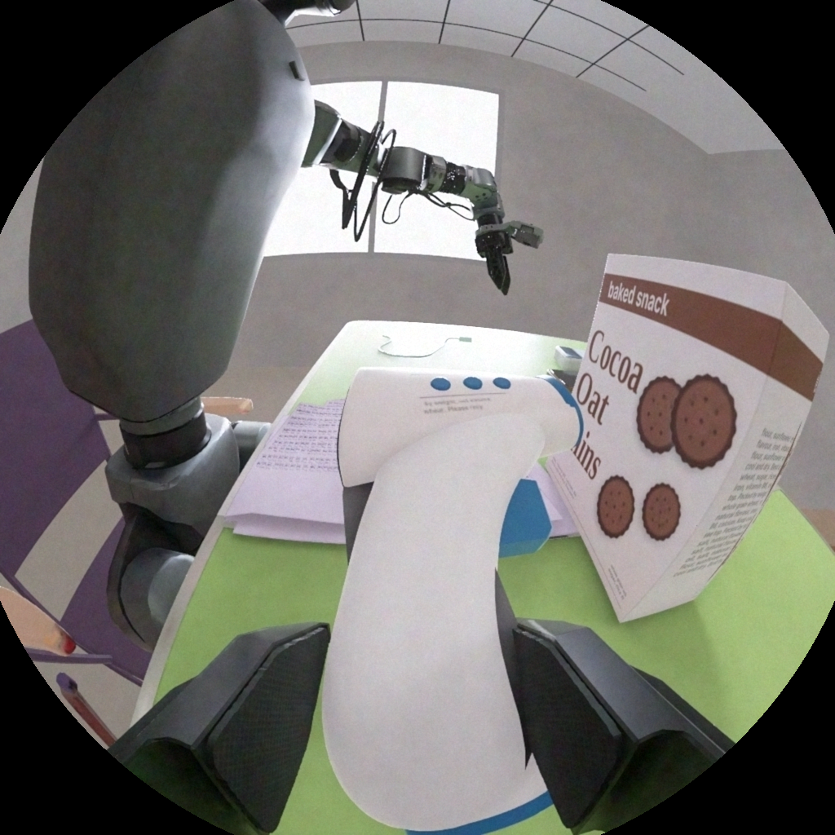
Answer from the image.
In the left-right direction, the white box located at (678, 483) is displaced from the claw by 11.5 cm to the right.
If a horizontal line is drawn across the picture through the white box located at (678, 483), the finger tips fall below it.
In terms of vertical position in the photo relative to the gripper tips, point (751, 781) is further down.
